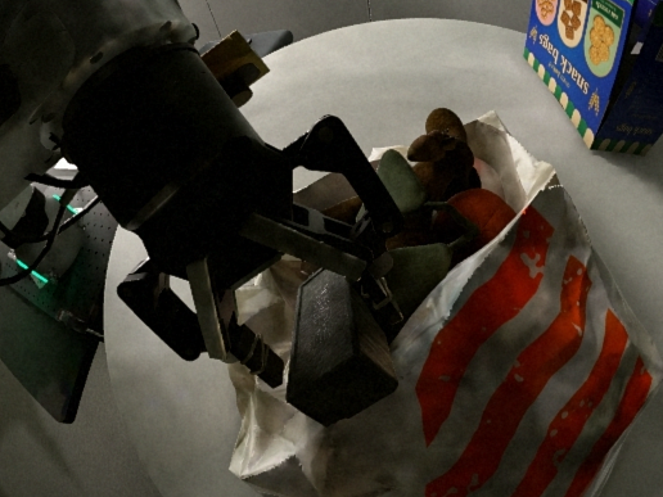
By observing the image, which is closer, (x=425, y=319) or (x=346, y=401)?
(x=346, y=401)

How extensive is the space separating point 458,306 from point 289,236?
0.098 meters

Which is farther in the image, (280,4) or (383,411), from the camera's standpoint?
(280,4)

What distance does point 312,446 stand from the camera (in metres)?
0.166

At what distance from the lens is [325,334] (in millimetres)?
178

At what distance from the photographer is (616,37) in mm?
206

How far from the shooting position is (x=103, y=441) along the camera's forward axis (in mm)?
1238

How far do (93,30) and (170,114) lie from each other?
46mm

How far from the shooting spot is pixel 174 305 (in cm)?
17.2

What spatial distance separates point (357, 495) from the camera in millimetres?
164

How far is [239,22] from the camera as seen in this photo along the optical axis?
1.320m

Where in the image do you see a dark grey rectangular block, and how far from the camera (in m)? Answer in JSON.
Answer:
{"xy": [339, 342], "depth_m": 0.162}

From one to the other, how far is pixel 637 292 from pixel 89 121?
0.431m

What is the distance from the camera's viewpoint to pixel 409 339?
17.8cm

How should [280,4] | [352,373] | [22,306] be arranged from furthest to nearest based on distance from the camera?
1. [280,4]
2. [22,306]
3. [352,373]

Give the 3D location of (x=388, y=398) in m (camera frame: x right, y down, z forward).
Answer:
(0.029, 0.076, 0.155)

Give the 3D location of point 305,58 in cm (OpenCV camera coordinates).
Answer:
(-4.8, -33.5, 51.8)

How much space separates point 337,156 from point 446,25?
0.613m
